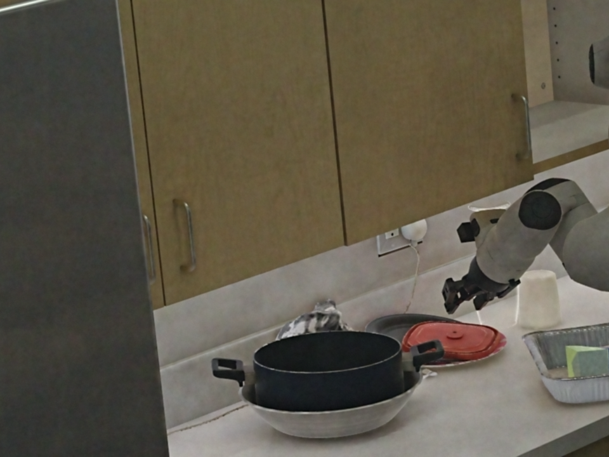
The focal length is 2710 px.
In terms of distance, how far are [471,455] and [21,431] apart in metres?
1.137

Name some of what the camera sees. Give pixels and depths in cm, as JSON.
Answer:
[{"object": "wide pan", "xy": [307, 424], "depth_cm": 429.3}, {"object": "cabinet door", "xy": [408, 68], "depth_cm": 427.1}]

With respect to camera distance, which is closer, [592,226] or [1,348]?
[1,348]

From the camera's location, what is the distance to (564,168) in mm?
5118

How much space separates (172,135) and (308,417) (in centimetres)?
58.6

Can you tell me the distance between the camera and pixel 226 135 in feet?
13.167

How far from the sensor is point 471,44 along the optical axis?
4.367m

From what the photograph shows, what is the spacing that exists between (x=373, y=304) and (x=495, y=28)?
61.9cm

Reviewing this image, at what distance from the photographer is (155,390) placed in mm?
3376

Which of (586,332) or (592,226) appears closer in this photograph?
(592,226)

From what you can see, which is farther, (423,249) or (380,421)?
(423,249)

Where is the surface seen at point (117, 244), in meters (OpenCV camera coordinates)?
(-0.228, 0.020, 3.305)

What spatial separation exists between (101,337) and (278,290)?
1.330m

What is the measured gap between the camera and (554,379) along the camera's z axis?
433.8 cm

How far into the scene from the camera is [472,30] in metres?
4.367

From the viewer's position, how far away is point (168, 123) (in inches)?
154.73

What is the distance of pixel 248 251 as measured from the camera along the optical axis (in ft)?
13.360

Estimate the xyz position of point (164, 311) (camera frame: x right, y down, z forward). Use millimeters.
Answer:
(-229, 137, 4441)
